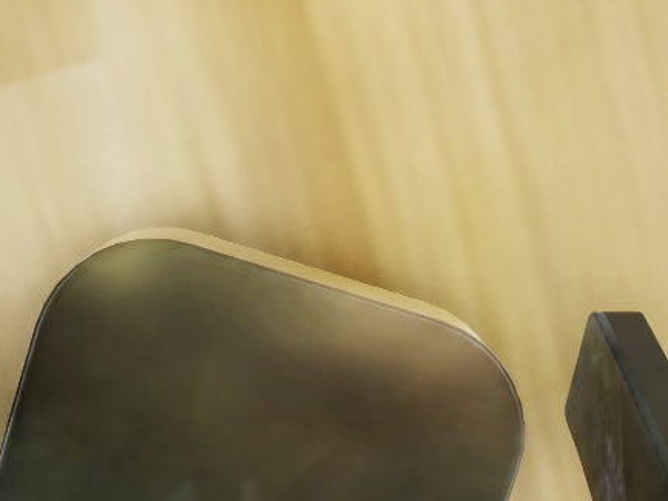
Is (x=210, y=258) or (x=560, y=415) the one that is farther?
(x=560, y=415)

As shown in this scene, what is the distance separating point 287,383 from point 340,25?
0.06 metres

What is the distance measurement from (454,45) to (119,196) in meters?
0.07

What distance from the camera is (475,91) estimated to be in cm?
15.3

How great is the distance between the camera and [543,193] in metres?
0.16

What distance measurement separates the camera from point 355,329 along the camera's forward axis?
0.13m

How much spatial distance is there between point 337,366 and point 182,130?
2.06 inches

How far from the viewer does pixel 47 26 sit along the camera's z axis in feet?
0.48

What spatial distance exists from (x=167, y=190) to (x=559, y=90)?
72 millimetres

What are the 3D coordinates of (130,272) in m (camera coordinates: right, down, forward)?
(-0.030, 0.003, 0.125)

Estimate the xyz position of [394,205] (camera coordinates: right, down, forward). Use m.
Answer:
(0.011, -0.008, 0.156)

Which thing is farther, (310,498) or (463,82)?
(463,82)

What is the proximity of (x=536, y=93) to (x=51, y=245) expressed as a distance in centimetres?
9.2

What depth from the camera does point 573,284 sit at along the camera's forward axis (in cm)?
16.0

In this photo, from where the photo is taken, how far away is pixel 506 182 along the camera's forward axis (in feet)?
0.51

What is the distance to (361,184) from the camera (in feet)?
0.51

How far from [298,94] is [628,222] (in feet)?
0.21

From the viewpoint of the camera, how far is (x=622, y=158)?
157mm

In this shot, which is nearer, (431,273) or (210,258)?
(210,258)

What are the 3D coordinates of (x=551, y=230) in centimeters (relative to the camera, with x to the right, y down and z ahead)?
(3.9, -0.4, 15.8)

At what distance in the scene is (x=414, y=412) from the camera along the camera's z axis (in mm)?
131
